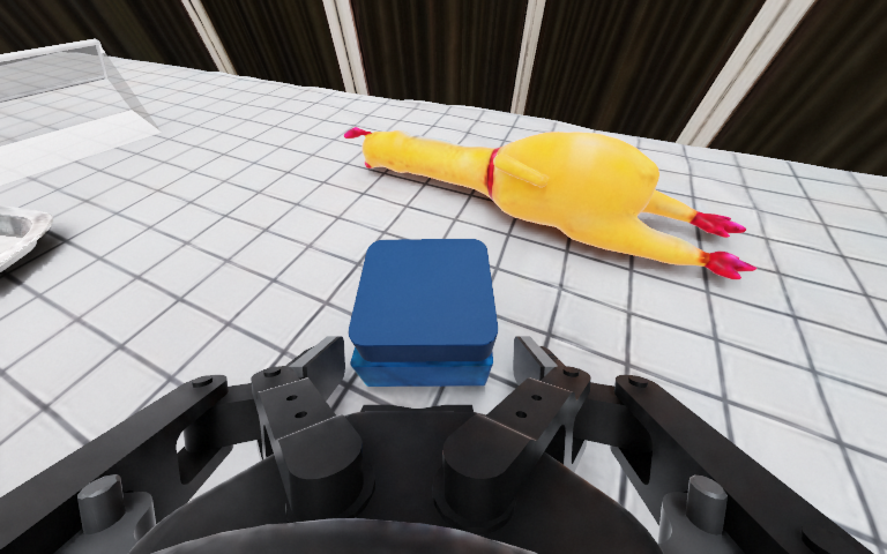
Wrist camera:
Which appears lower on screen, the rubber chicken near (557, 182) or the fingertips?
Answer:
the fingertips
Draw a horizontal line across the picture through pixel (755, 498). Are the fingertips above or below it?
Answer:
above
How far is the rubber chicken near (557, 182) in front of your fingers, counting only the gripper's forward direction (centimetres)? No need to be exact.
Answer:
approximately 5 cm
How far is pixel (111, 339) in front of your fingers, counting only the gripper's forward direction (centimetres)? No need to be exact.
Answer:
approximately 3 cm
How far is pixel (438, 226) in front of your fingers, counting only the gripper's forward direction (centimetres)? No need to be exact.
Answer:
approximately 10 cm
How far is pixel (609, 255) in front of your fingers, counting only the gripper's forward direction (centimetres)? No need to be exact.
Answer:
approximately 7 cm
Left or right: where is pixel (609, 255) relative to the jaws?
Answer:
right
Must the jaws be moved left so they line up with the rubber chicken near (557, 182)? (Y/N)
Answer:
N
